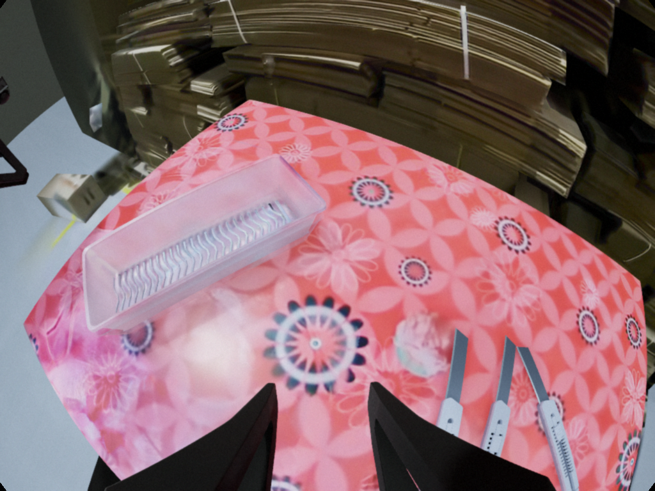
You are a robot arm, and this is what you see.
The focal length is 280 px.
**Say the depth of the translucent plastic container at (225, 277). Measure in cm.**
It's roughly 27.7 centimetres from the lens.

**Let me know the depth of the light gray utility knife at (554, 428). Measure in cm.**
Close to 18.5 centimetres.

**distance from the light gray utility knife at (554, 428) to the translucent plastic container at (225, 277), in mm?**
Best guess: 403 millimetres.

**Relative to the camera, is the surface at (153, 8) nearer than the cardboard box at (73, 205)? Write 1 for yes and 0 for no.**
1

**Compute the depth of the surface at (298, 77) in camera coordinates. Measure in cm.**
The surface at (298, 77) sits about 59.4 centimetres away.

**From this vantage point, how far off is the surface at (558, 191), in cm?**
Roughly 47.2 centimetres.

